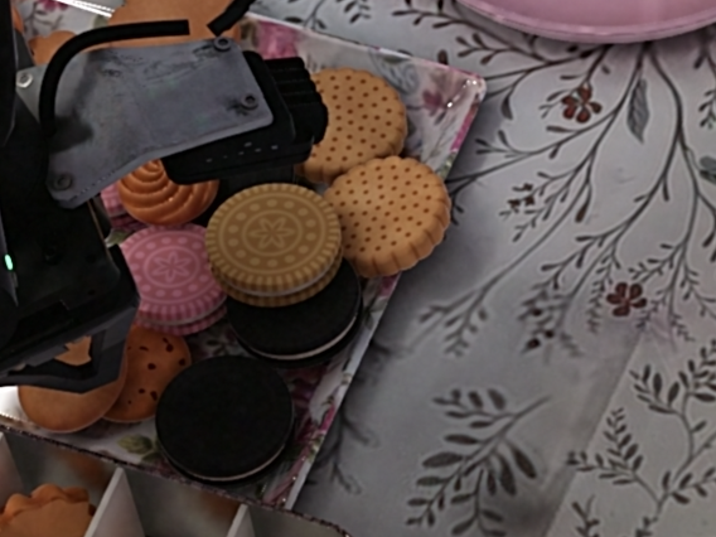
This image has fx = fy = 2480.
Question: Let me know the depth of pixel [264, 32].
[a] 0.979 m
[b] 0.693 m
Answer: [a] 0.979 m

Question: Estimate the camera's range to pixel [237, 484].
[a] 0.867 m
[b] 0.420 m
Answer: [a] 0.867 m

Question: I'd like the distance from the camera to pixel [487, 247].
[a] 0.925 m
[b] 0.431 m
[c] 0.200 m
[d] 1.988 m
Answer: [a] 0.925 m

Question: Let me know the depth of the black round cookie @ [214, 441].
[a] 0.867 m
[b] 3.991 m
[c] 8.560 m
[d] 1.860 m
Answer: [a] 0.867 m

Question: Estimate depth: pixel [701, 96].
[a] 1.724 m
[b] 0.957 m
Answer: [b] 0.957 m

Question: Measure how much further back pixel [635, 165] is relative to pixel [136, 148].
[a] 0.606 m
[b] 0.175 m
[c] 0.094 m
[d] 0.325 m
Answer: [b] 0.175 m

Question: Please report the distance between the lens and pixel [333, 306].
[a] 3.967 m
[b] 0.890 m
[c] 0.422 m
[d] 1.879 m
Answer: [b] 0.890 m

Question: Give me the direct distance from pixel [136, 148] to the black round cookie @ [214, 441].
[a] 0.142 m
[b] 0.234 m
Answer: [a] 0.142 m

